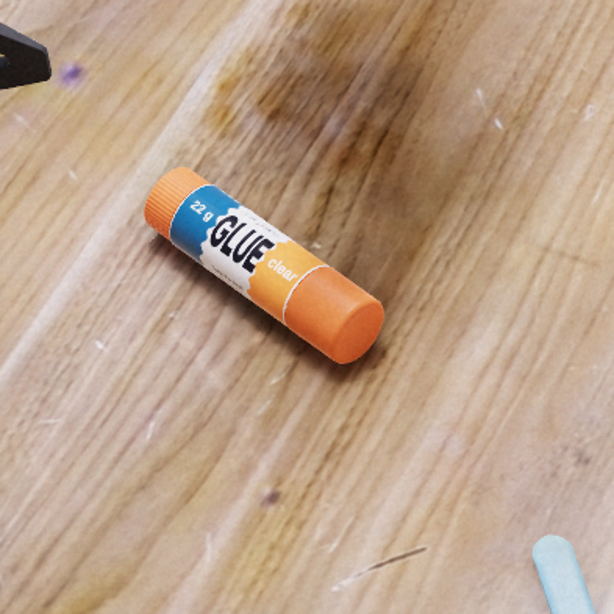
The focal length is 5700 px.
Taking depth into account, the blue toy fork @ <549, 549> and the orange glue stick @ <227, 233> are 0.2 metres apart.
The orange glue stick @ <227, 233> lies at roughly 2.1 metres from the camera.
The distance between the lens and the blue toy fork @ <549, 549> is 2.0 metres.
